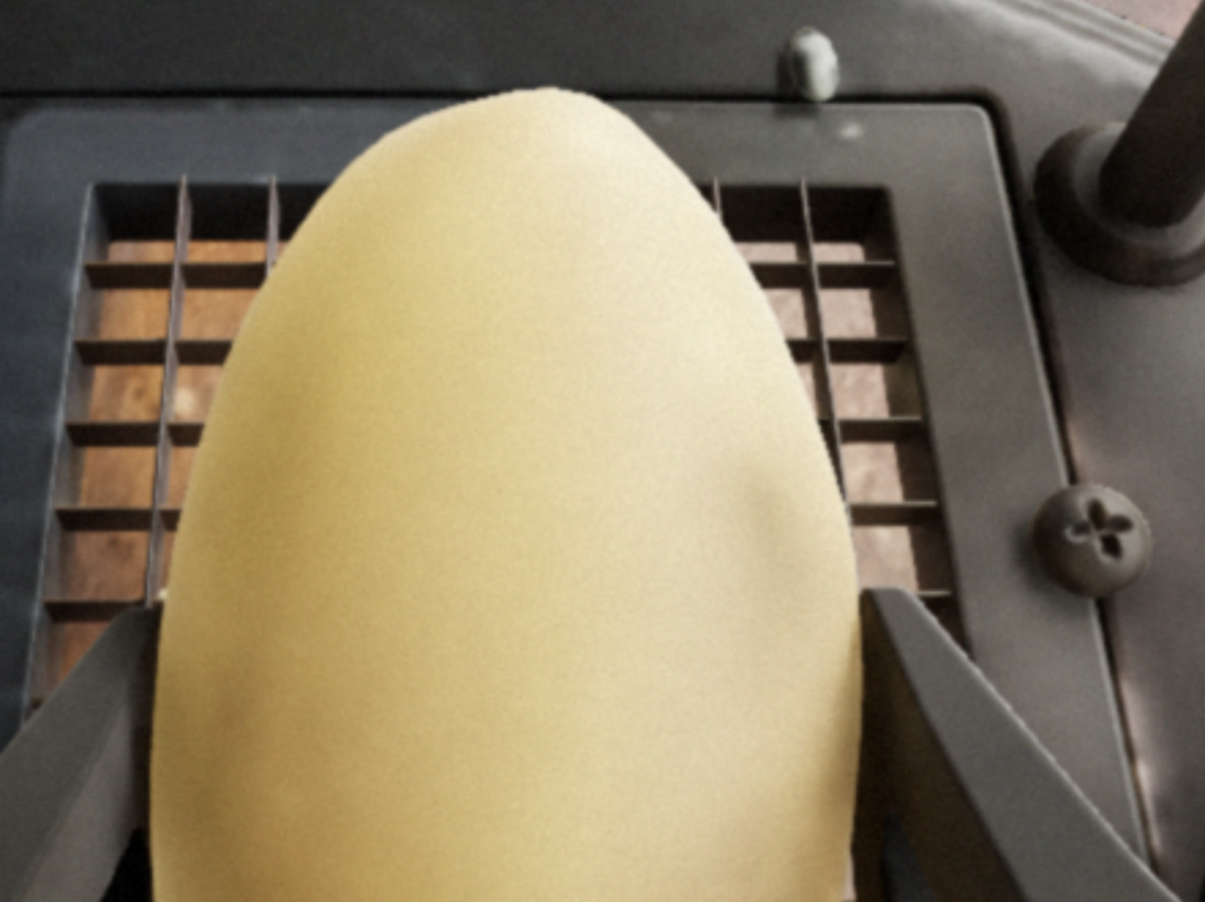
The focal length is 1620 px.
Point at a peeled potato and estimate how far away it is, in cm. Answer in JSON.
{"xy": [429, 862], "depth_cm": 9.2}
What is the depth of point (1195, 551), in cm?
17.0
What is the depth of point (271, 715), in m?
0.098
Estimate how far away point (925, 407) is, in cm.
17.8
